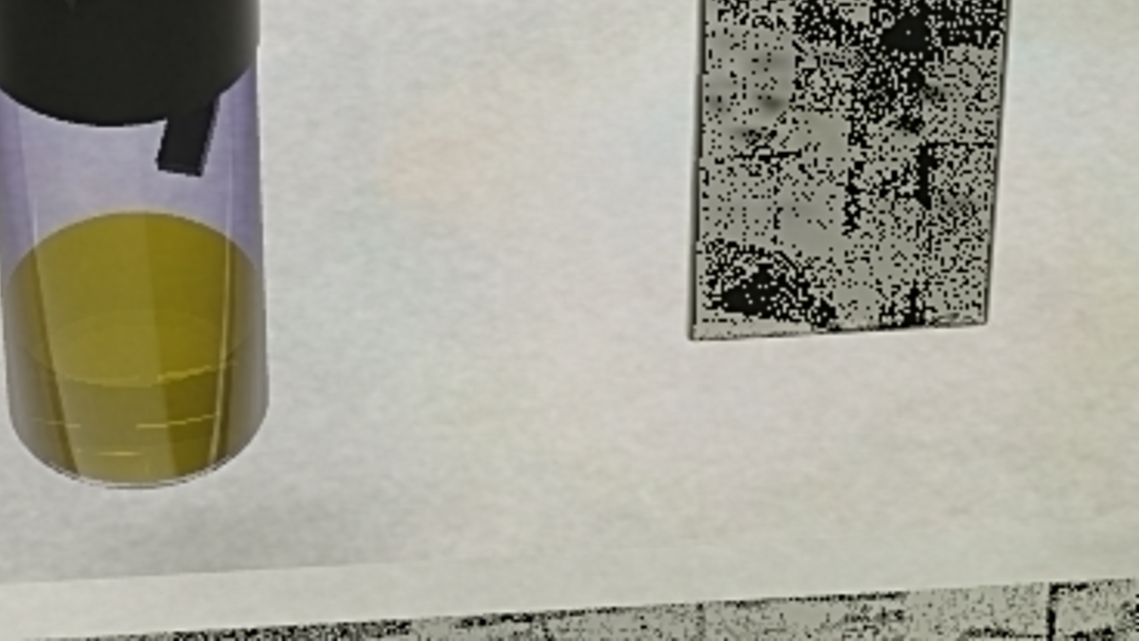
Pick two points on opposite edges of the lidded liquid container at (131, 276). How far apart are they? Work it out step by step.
Physical size ≈ 6.8 cm
Opposite edges: (0, 284), (262, 269)
Size in pixels = √((262 − 0)² + (284 − 269)²) = 262 px
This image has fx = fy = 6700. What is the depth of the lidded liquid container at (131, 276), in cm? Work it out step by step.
Depth = focal length × physical size / size in pixels = 6700 × 6.8 / 262 = 173.9 cm
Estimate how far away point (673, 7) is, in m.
1.97
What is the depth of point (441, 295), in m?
1.87
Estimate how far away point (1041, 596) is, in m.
1.66
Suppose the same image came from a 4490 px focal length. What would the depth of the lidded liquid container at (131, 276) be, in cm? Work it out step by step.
Depth = focal length × physical size / size in pixels = 4490 × 6.8 / 262 = 116.5 cm
